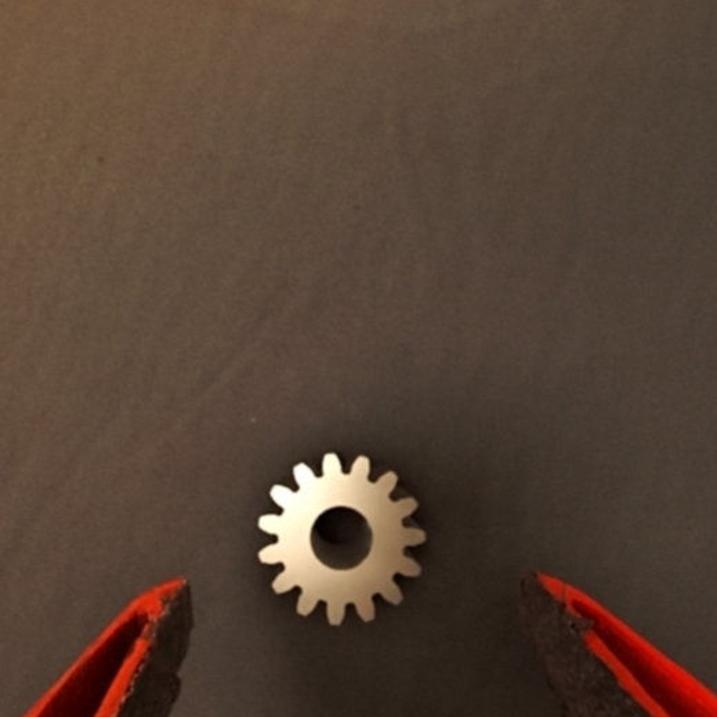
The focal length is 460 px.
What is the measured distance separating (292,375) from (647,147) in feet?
0.452

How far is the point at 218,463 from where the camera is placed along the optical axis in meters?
0.137

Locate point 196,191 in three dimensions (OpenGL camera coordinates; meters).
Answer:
(-0.055, 0.055, -0.151)

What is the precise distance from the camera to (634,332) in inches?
6.12

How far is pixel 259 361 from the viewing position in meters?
0.144

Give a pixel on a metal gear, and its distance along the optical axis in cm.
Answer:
[369,554], 11.3 cm

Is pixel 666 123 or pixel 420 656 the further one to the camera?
pixel 666 123

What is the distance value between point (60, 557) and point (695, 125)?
0.806 ft

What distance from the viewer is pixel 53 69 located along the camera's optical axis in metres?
0.154

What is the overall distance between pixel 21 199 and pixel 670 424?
0.221 meters

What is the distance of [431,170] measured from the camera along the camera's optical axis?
15.9cm

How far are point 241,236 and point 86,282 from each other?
0.053 m

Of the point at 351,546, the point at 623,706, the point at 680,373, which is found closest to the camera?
the point at 623,706

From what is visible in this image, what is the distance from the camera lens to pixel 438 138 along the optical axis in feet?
0.528

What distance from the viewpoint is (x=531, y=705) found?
134 mm

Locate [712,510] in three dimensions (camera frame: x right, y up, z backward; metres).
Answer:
(0.104, -0.046, -0.148)

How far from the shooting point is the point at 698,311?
0.158 metres

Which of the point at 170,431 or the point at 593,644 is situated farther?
the point at 170,431
